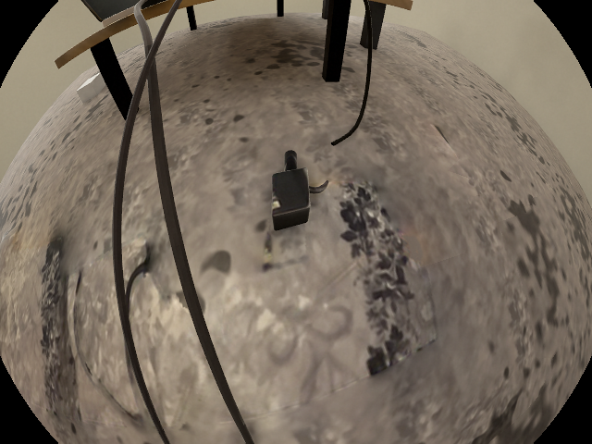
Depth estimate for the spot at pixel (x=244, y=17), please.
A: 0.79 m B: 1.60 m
A
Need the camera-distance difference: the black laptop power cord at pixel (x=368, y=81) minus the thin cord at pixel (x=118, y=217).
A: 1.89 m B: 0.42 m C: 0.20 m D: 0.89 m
C
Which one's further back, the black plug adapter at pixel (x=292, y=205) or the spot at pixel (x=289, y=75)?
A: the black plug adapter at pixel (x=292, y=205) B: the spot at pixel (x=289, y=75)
B
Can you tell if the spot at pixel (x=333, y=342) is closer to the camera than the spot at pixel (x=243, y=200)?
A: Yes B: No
A
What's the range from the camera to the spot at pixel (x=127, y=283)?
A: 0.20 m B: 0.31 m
A
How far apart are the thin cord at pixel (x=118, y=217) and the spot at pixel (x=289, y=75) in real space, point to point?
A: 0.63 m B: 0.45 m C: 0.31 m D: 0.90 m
B
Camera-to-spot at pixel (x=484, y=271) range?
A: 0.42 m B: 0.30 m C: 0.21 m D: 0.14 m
C
